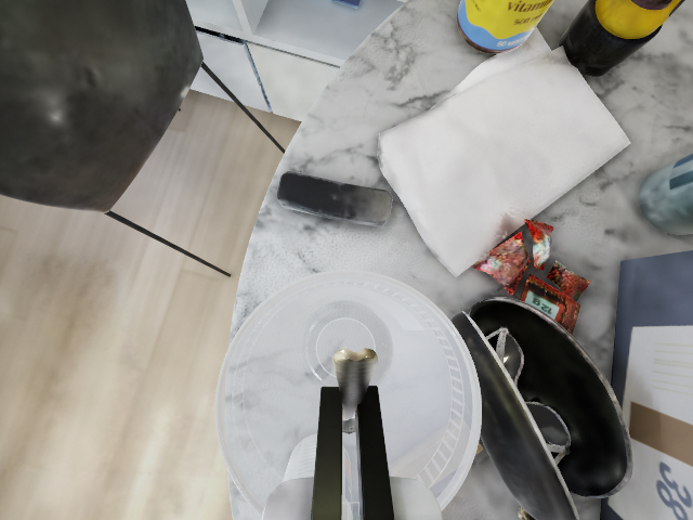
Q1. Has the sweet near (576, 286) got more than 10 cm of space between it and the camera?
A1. Yes

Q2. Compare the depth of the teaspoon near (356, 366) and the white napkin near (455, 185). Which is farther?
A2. white napkin

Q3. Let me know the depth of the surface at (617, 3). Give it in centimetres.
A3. 24.8

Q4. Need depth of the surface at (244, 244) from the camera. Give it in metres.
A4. 1.030

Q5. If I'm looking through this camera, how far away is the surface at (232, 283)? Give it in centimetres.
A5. 101.1

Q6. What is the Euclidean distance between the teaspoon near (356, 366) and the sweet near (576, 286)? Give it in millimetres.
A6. 294

